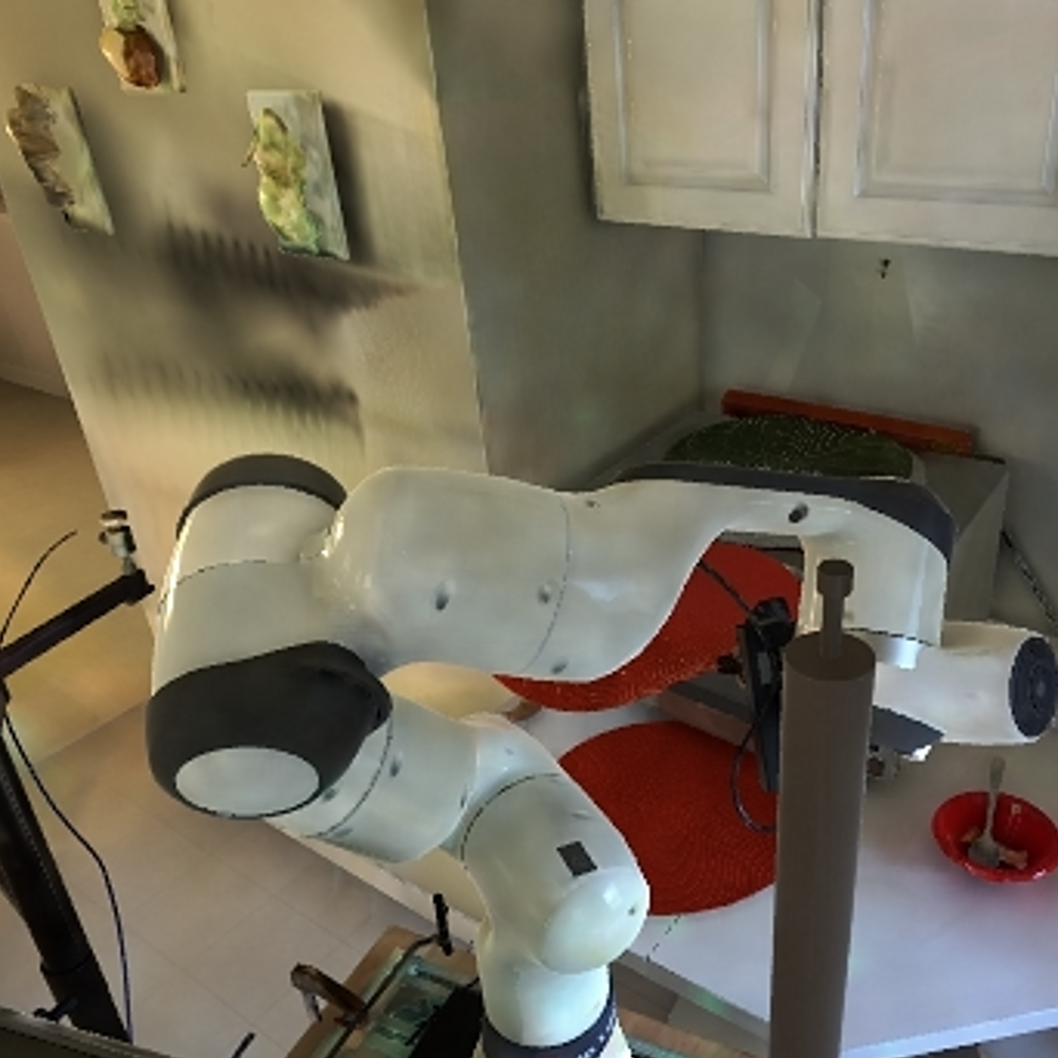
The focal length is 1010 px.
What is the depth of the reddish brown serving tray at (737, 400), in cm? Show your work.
Real size ≈ 43.2 cm
Edges: (721, 400), (971, 445)
Size in pixels = sqrt((971 - 721)^2 + (445 - 400)^2) = 254 px
Depth = focal length * real size / size in pixels = 1010 * 43.2 / 254 = 171.8 cm
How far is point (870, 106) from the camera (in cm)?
116.8
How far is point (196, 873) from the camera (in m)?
2.30
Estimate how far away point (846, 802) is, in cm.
36.4
